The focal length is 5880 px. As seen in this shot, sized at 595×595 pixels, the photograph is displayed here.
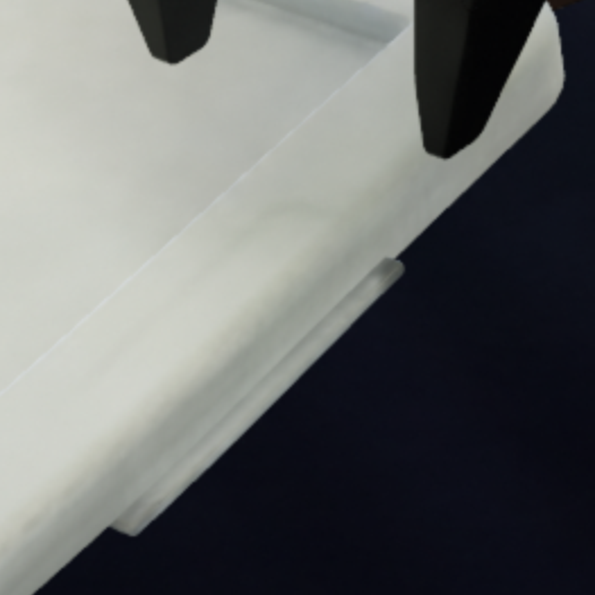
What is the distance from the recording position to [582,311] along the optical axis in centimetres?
216.6

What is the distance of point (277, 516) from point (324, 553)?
0.091 ft

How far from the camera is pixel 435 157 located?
0.952 metres

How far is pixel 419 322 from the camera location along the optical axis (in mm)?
2170

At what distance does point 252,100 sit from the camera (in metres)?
0.976

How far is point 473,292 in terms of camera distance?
2181 mm

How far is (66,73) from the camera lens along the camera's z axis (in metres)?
0.988

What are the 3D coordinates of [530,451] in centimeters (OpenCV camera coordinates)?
(8.3, 5.5, 210.3)

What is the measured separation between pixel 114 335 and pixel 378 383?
1.225 meters

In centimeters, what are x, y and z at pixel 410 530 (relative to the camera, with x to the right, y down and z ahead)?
(4.0, 8.2, 207.4)

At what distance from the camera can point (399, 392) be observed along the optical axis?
7.014ft

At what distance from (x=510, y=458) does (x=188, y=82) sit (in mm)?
1127

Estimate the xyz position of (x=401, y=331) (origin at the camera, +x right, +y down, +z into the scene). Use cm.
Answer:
(3.8, 1.3, 216.7)

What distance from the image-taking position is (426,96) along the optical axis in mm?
911

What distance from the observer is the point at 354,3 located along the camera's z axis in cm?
98.6
